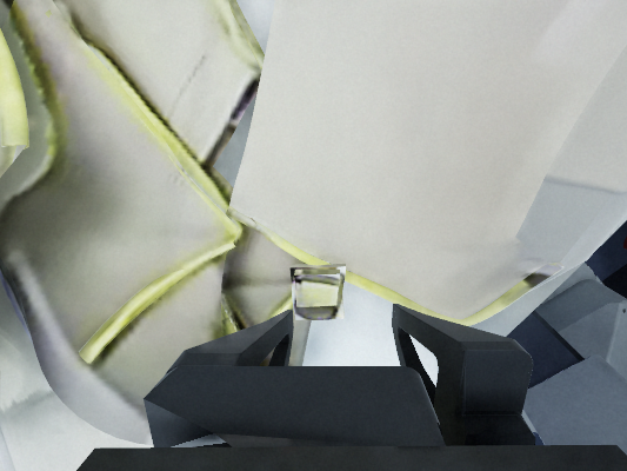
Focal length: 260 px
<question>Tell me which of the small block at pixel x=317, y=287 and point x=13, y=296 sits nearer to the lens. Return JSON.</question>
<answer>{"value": "point x=13, y=296"}</answer>
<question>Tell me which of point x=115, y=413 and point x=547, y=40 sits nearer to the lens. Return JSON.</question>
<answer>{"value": "point x=547, y=40"}</answer>
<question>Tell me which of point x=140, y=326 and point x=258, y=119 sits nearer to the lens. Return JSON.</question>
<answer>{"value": "point x=140, y=326"}</answer>
